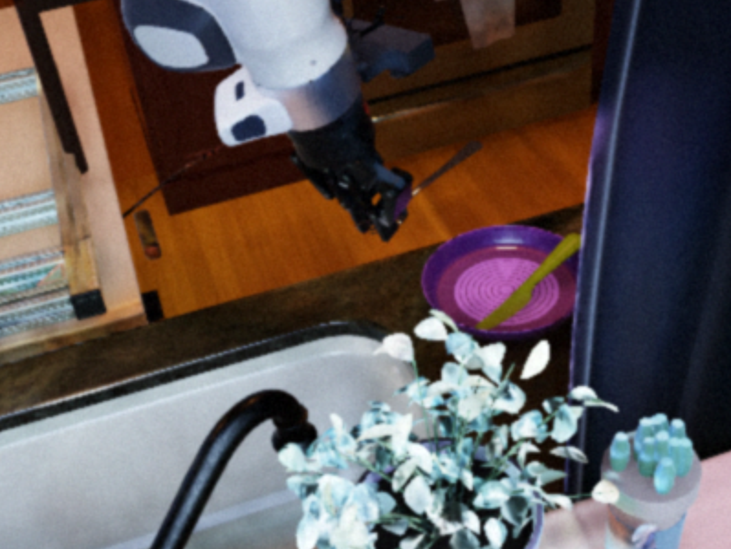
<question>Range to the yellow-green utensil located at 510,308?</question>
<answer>Around 116.1 centimeters</answer>
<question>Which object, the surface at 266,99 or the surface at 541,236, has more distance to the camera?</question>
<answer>The surface at 541,236</answer>
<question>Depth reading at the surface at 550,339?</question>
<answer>Around 113.5 centimeters</answer>
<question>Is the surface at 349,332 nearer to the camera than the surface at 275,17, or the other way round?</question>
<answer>The surface at 275,17</answer>
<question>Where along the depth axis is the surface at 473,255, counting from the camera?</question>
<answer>Around 125.0 centimeters</answer>
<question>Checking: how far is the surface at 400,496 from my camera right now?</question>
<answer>Around 54.1 centimeters</answer>
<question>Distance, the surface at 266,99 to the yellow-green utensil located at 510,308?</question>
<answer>Around 39.5 centimeters</answer>
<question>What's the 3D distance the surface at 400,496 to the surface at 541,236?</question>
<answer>Around 74.2 centimeters</answer>
